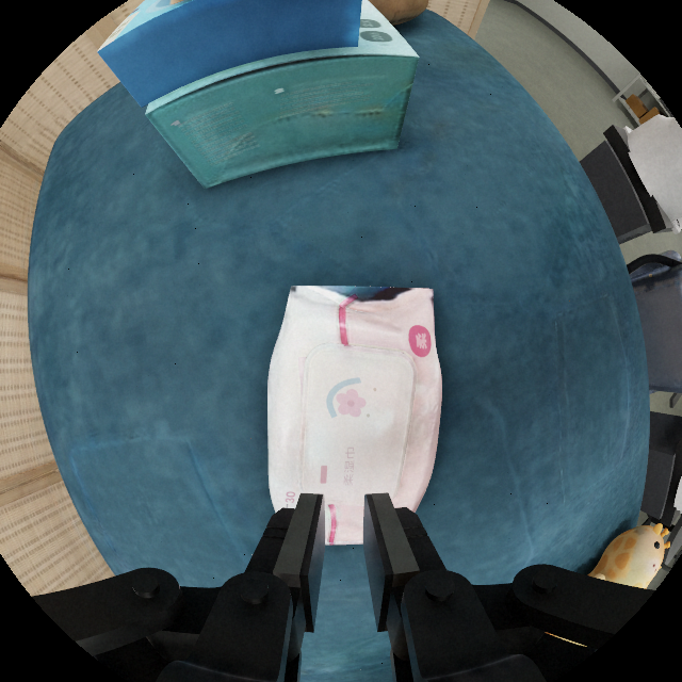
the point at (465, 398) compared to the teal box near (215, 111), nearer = teal box near (215, 111)
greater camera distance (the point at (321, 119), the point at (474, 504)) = point at (474, 504)
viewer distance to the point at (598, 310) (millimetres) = 181
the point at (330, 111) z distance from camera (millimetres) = 136
